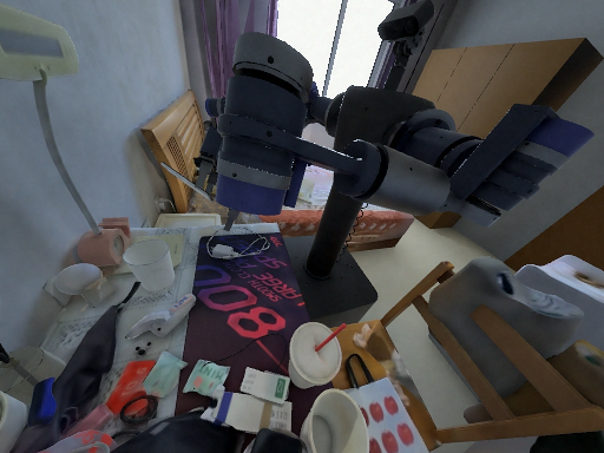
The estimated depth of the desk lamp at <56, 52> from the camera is 31.6 centimetres.
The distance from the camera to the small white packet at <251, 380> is 34.6 centimetres.
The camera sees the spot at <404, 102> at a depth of 47.1 centimetres.
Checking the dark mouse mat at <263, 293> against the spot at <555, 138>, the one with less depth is the spot at <555, 138>.
